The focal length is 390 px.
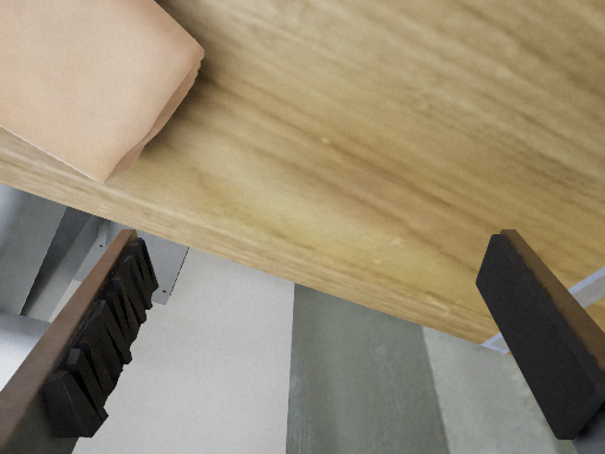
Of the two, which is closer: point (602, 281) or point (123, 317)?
point (123, 317)

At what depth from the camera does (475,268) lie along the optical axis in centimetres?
19.8

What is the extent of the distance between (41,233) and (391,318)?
1.950ft

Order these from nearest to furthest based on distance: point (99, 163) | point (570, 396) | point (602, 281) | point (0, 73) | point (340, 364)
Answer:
point (570, 396) < point (0, 73) < point (99, 163) < point (602, 281) < point (340, 364)

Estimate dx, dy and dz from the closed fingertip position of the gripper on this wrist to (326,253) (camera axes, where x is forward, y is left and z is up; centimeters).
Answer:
(8.1, -0.8, -0.4)

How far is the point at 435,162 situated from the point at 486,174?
2.2 cm

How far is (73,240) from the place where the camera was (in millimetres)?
655

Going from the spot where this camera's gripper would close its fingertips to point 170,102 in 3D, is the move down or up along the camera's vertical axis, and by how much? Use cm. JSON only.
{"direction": "up", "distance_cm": 4.6}

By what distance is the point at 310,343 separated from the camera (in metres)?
1.070

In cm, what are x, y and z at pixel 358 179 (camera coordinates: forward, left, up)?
(16.2, -2.3, 2.0)

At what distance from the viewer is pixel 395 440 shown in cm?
63.3

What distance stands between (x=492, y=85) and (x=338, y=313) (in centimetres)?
88.1

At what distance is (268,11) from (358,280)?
13.6cm

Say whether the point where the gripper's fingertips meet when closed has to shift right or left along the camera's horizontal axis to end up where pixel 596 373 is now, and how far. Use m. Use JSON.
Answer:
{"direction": "right", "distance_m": 0.050}

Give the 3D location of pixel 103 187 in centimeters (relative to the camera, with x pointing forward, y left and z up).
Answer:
(17.1, 8.7, 1.7)

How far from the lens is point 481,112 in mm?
140

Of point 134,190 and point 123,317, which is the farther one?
point 134,190

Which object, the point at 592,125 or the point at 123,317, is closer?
the point at 123,317

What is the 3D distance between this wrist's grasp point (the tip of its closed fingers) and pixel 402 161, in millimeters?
65

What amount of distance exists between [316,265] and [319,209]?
3.8cm

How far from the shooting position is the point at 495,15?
4.67 inches

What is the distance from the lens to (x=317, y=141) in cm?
15.1

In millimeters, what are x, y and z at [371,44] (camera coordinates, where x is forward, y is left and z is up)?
(126, -22, 59)

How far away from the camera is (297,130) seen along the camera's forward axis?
0.486ft

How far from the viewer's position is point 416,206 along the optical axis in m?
0.171

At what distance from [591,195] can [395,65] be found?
10.5 centimetres

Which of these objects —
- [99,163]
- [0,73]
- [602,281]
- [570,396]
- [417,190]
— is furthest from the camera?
[602,281]
